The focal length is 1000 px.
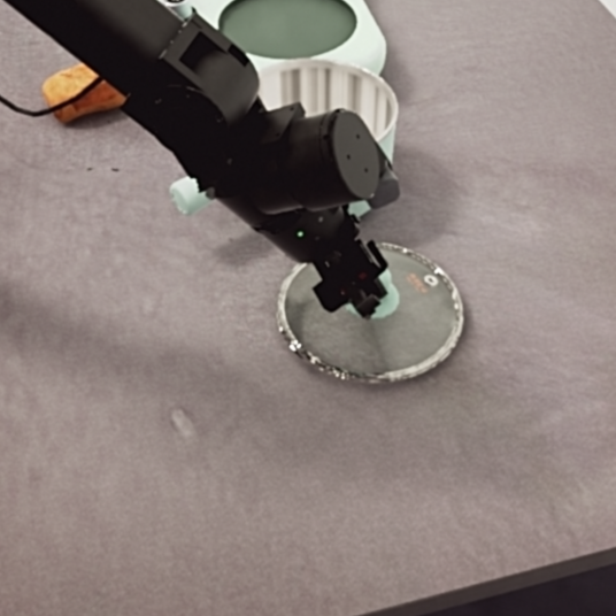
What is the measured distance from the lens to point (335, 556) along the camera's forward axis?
28.98 inches

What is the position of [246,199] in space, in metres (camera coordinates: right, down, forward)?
(-0.042, -0.075, 0.691)

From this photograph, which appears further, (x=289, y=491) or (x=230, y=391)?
(x=230, y=391)

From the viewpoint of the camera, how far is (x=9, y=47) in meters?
1.190

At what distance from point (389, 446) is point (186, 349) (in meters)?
0.197

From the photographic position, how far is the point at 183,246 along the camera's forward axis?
95.7cm

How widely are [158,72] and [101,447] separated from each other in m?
0.313

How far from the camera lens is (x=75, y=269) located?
36.91 inches

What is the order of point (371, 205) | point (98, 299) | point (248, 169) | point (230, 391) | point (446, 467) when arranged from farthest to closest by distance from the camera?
point (98, 299) → point (230, 391) → point (446, 467) → point (371, 205) → point (248, 169)

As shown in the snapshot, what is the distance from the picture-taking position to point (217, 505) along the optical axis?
766mm

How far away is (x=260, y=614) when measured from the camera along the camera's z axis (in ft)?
2.320

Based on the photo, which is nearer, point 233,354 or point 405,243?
point 233,354

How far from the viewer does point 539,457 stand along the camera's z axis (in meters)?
0.791

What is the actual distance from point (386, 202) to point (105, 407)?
290 millimetres

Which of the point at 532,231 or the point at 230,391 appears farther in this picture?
the point at 532,231

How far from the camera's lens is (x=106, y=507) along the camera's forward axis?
2.513 ft

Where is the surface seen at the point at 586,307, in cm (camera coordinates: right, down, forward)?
(25.0, -0.1, 89.9)

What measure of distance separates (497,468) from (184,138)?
0.353 m

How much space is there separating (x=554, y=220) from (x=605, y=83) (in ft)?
0.818

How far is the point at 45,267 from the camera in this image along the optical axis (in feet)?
3.084

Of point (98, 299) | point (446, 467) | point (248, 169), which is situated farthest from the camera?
point (98, 299)

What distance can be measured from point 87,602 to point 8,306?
30.6 centimetres

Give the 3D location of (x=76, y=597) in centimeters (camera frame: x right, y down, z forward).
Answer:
(-16.3, 20.3, 71.8)
